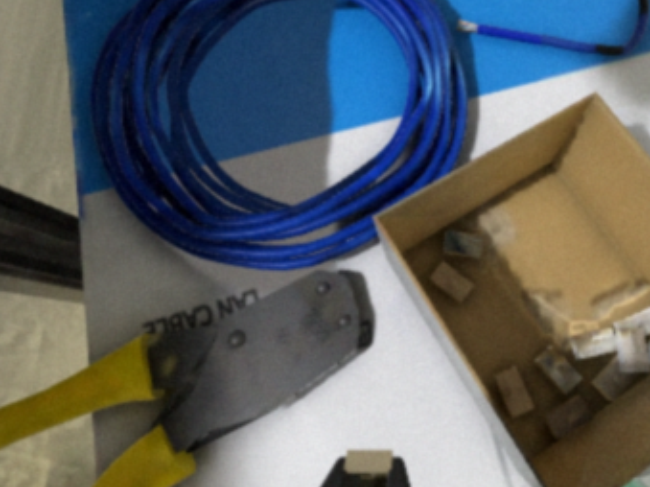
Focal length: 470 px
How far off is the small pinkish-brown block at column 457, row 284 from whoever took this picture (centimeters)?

That's 23.9 cm.

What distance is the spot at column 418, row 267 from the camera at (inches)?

That's 10.1 in.

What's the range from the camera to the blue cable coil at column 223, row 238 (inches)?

It's about 10.3 in away.

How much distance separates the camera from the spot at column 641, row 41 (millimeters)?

I'd estimate 258 mm.

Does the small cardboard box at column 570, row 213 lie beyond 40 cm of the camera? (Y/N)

N.

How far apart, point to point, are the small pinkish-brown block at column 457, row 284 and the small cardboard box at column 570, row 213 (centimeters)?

7.9 cm or so.

